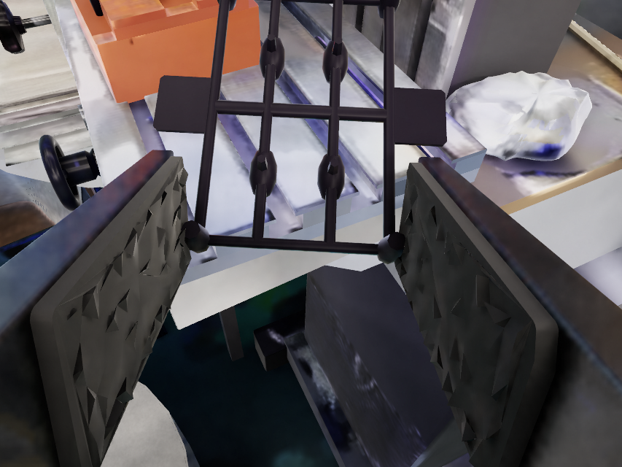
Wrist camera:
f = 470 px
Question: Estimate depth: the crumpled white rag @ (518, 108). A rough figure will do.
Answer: 27 cm

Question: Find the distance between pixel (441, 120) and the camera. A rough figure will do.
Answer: 10 cm

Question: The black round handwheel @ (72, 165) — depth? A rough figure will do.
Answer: 26 cm

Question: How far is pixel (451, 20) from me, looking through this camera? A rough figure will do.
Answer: 26 cm

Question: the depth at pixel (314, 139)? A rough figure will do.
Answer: 19 cm

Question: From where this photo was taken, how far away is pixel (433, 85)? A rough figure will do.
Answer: 29 cm

